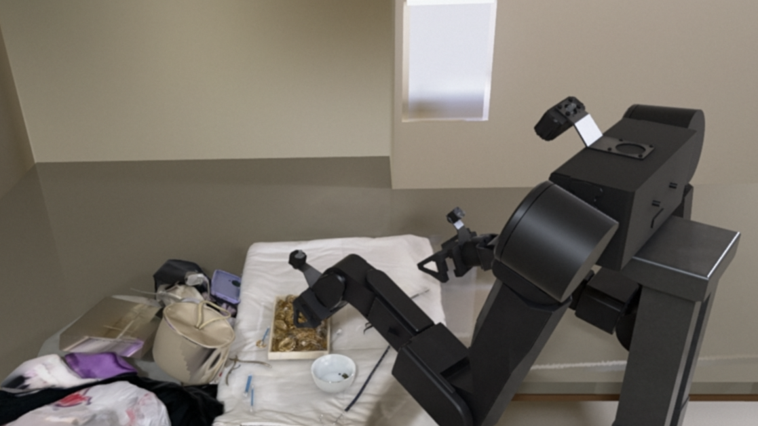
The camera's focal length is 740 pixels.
### Determine the physical width of the white bowl located at [338, 364]. Tell me briefly.
Roughly 0.09 m.

